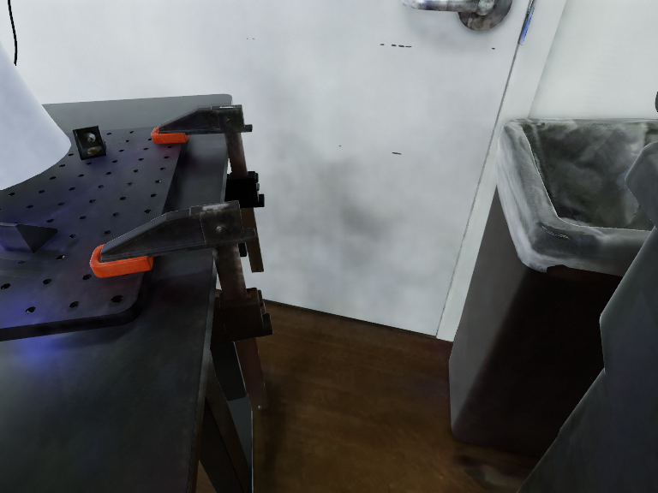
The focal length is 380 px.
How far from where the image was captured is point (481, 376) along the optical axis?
742mm

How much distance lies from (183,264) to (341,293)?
0.916 metres

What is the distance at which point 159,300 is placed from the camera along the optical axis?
25.7cm

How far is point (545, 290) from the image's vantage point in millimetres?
533

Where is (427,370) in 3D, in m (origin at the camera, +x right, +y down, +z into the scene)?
(0.287, 0.359, 1.100)

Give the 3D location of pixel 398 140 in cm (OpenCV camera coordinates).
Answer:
(15.2, -23.1, 82.8)

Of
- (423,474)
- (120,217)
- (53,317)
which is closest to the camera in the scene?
(53,317)

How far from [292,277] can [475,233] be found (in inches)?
22.09

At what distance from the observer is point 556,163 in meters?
0.731

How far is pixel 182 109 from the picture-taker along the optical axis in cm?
54.0

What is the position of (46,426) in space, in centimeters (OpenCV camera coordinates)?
(-14.2, 9.1, 19.1)

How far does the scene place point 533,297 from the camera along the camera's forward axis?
1.807 ft

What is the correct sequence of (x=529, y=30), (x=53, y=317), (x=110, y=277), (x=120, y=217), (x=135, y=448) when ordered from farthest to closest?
(x=529, y=30)
(x=120, y=217)
(x=110, y=277)
(x=53, y=317)
(x=135, y=448)

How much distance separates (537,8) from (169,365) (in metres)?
0.752

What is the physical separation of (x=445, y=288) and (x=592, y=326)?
491 millimetres

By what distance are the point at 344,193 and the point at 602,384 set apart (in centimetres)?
71.2

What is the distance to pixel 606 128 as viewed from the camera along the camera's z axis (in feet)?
2.251

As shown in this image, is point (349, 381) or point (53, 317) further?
point (349, 381)

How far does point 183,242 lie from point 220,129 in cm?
20.5

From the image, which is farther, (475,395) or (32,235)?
(475,395)

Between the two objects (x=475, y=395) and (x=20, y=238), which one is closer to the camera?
(x=20, y=238)

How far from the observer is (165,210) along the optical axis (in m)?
0.329

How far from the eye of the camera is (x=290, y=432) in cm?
96.4
